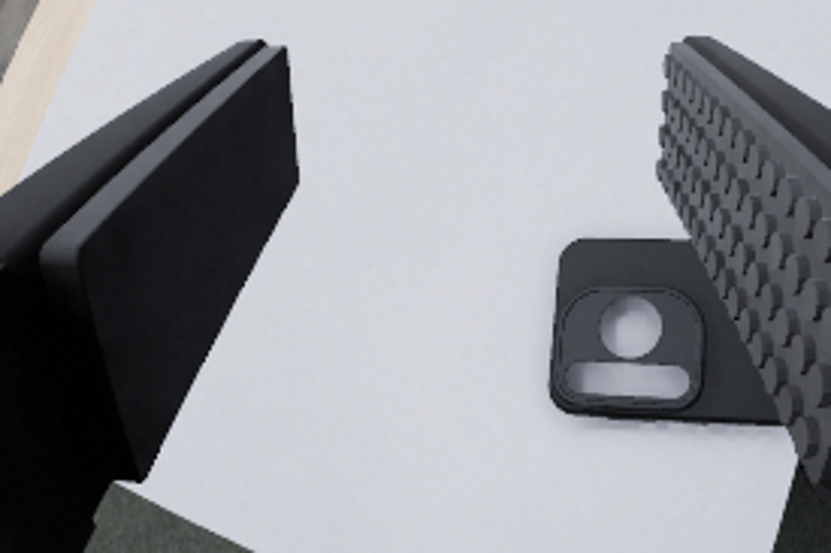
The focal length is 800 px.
Prompt: does the gripper need to shift right to line up with the black phone case at (611, 273)
Response: yes

Prompt: Measured only along the gripper's pointing direction, how far away from the fingertips is pixel (675, 346)? [meters] Just the number.
Response: 0.166

Prompt: Estimate the left/right move needed to align the gripper with pixel (696, 412). [meters] Just the number. Positive means left.
Response: -0.093

Prompt: How much reach is still needed along the approach axis to get level with the black phone case at (611, 273)? [meters] Just the number.
Response: 0.196

Prompt: Along the direction of approach, how far does pixel (696, 412) lie ahead of the tips? [meters] Just the number.
Response: 0.147

